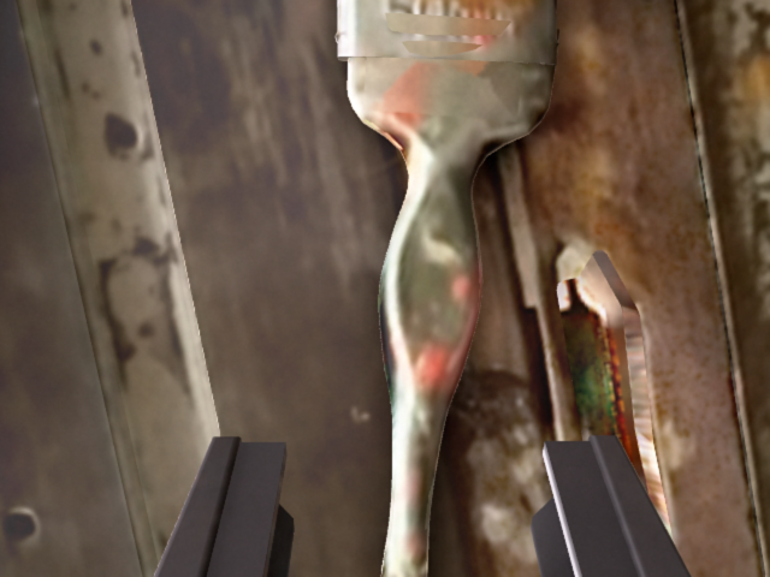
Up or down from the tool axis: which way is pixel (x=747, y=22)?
up
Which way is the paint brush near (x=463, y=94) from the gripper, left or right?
right
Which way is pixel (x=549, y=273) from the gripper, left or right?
right
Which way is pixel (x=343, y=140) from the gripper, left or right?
left
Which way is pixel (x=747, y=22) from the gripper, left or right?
right
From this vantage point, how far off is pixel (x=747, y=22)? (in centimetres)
~17.3 centimetres
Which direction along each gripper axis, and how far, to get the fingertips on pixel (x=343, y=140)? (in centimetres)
left 1.5 centimetres / up 3.2 centimetres / forward 8.4 centimetres
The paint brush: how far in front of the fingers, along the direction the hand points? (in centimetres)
~7.4 centimetres
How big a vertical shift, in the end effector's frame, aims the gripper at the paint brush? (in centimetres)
up 4.7 centimetres
